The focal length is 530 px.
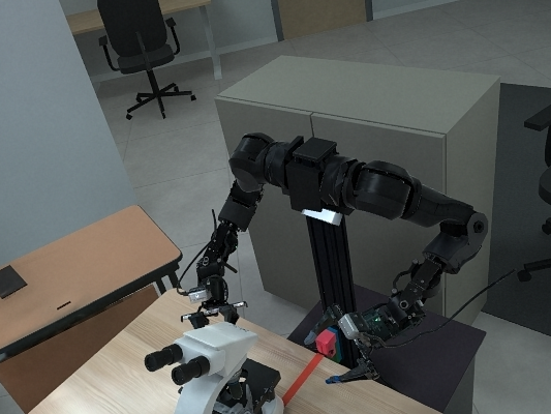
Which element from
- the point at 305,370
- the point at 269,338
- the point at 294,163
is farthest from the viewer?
the point at 269,338

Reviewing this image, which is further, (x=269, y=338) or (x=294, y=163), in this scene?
(x=269, y=338)

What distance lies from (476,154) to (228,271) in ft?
4.864

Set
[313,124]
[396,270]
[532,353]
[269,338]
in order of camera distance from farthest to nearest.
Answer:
[532,353] > [396,270] > [313,124] > [269,338]

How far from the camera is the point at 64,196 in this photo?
9.226ft

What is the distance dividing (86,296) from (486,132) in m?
1.368

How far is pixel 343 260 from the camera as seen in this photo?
3.940 feet

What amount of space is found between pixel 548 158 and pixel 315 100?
1.150 meters

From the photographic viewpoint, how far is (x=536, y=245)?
2541 millimetres

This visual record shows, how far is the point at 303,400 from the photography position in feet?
3.995

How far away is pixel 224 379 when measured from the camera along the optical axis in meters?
0.961

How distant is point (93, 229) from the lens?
6.293 ft

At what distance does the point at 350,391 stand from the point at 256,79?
50.07 inches

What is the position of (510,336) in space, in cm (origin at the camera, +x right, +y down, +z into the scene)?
(94.1, 52.0, 215.8)

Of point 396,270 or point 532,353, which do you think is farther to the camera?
point 532,353

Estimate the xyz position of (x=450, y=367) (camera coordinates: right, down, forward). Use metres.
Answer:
(0.481, 0.442, 1.478)

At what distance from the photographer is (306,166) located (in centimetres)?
105.0

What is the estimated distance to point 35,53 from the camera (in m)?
2.511

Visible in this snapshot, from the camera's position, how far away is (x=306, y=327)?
1.686 meters

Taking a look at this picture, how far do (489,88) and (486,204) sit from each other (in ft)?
1.505

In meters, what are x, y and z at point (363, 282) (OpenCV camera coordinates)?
(0.335, 0.285, 2.040)

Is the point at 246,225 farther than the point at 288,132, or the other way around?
the point at 288,132

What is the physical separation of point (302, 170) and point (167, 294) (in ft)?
2.445
